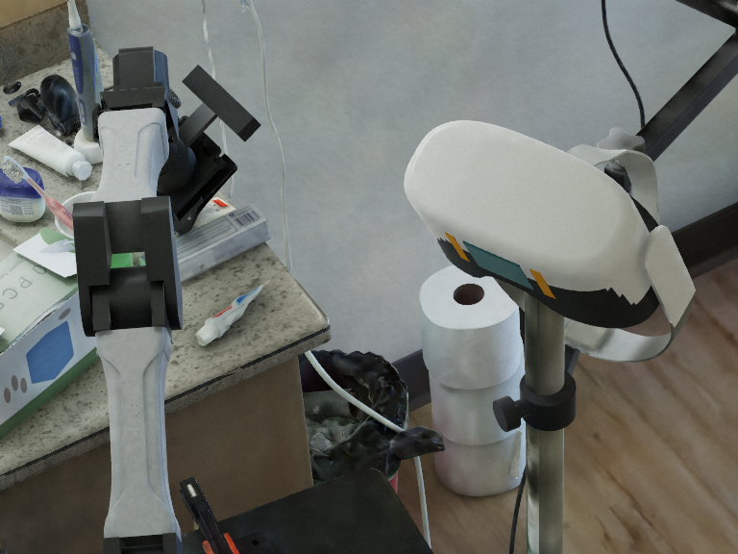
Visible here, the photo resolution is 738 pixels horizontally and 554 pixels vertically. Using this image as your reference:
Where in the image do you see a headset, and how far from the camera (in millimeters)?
[495,191], 1895 millimeters

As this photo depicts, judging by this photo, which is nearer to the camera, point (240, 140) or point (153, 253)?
point (153, 253)

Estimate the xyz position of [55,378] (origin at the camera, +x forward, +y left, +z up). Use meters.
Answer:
(2.742, 0.321, -0.104)

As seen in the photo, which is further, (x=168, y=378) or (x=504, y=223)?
(x=168, y=378)

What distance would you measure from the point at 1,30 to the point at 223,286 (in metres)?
0.451

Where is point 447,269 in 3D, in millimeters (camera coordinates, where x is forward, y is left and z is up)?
(3587, -105, 10)

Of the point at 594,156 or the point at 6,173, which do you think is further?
the point at 6,173

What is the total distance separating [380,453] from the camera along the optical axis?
11.403ft

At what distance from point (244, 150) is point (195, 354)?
675mm

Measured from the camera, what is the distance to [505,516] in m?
3.724

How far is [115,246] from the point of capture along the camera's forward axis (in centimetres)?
250.3

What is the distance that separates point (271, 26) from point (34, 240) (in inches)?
25.78

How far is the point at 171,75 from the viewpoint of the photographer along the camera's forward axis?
3.276 metres

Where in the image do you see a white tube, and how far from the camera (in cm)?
(39, 145), 300.7 cm

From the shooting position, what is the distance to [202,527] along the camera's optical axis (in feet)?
8.648

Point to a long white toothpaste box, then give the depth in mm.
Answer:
(214, 237), 2869 mm

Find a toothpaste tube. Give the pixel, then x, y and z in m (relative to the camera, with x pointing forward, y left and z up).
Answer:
(225,316), at (2.793, 0.150, -0.042)

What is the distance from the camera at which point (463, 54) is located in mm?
3519

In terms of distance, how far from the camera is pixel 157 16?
10.527ft

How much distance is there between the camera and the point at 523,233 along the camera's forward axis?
1877mm

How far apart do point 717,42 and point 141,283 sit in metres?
1.513
